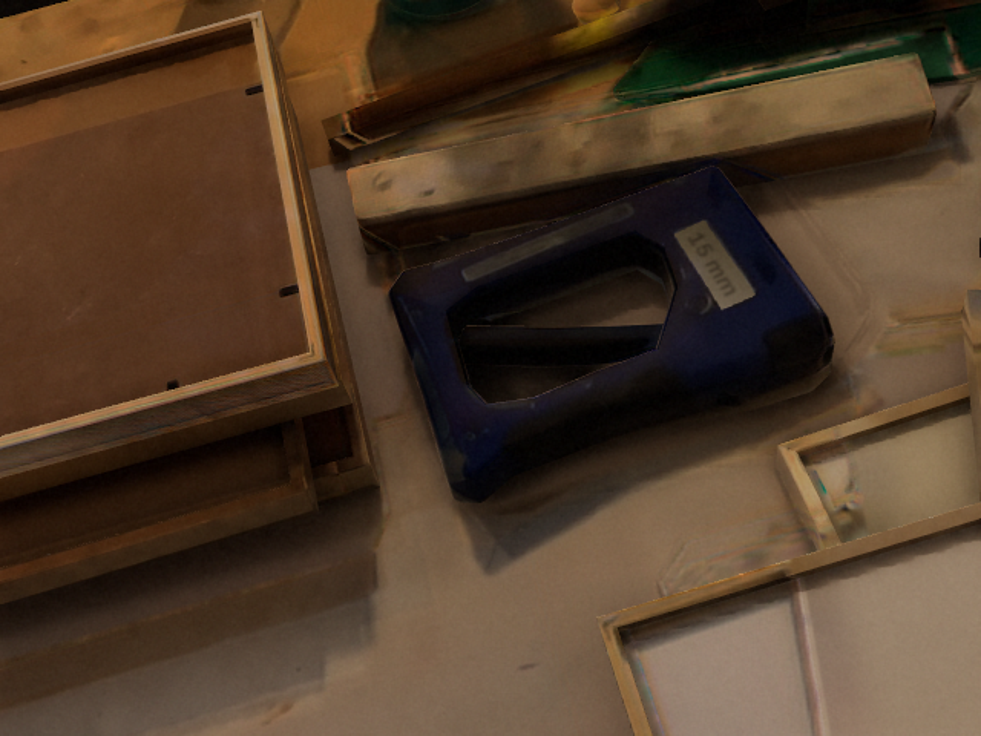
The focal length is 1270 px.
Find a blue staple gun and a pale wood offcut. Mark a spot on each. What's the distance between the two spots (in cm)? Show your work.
Blue staple gun: pixel (771, 325), depth ≈ 57.3 cm
Pale wood offcut: pixel (482, 198), depth ≈ 64.1 cm
Offset across the image ≈ 14.6 cm
Depth offset = 64.1 - 57.3 = 6.8 cm
Distance = √(offset across the image² + depth offset²) = √(14.6² + 6.8²) = 16.1 cm
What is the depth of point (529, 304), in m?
0.628
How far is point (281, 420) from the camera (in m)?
0.567
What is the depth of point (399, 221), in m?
0.648
